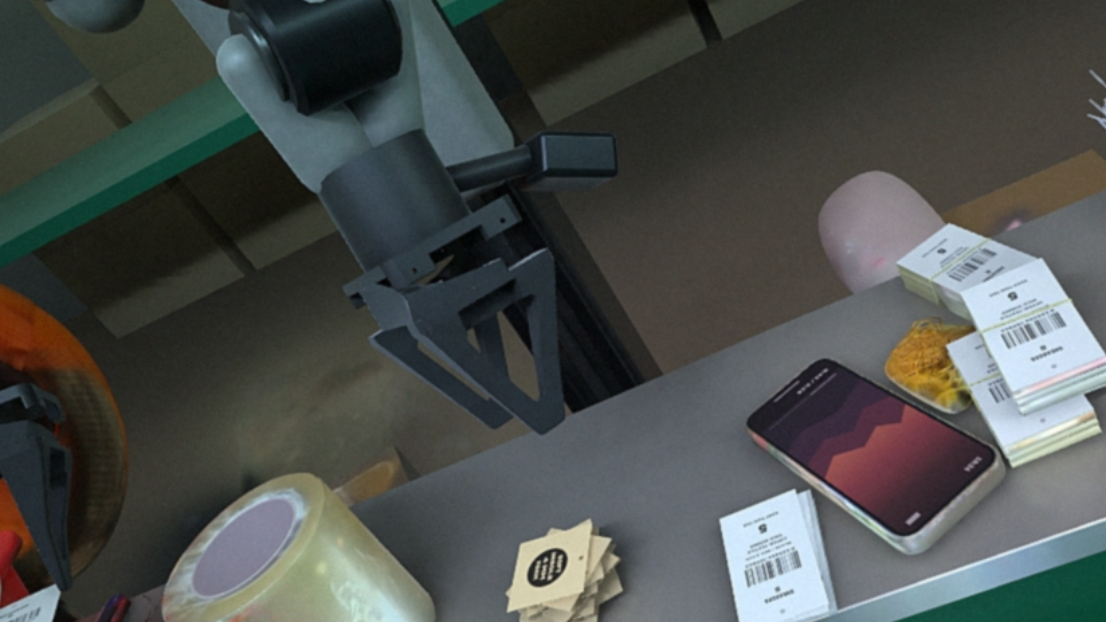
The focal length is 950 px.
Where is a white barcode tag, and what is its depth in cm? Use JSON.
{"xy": [756, 568], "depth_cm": 49.7}
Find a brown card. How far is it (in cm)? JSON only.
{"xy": [564, 554], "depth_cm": 54.0}
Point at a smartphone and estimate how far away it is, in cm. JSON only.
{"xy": [910, 481], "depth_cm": 48.8}
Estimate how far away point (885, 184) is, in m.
0.921
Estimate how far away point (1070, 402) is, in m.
0.472
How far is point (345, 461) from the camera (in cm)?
229.2
